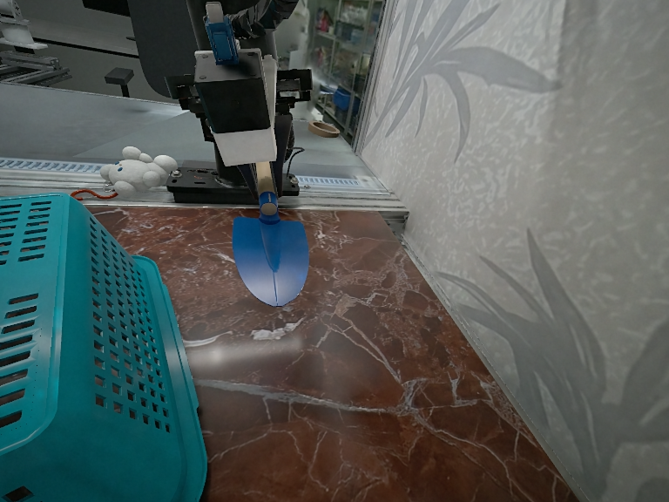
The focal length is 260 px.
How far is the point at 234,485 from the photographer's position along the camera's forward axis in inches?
6.74

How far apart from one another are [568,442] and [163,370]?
38.9cm

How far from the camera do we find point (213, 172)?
41.3cm

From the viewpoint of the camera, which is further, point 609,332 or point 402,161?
point 402,161

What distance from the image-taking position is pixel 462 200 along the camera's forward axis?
15.58 inches

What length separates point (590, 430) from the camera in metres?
0.248

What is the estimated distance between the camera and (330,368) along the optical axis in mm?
244

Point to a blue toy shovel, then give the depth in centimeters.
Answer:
(258, 242), 21.4 centimeters

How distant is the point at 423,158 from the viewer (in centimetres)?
47.9

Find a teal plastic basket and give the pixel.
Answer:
(139, 457)

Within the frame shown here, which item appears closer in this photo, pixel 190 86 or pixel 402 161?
pixel 190 86

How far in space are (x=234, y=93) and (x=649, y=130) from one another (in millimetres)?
313

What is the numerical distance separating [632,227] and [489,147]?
0.180m

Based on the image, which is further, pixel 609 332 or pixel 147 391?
pixel 609 332

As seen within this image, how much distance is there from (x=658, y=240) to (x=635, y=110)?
10.9cm

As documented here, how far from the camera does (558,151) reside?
0.893 feet

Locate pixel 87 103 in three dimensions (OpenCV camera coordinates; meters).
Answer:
(-0.618, -0.370, 0.655)

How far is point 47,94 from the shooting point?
0.651 meters

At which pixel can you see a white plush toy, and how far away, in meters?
[134,171], 0.381 meters

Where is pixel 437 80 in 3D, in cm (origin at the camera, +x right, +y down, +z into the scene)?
(17.3, -28.6, 43.9)
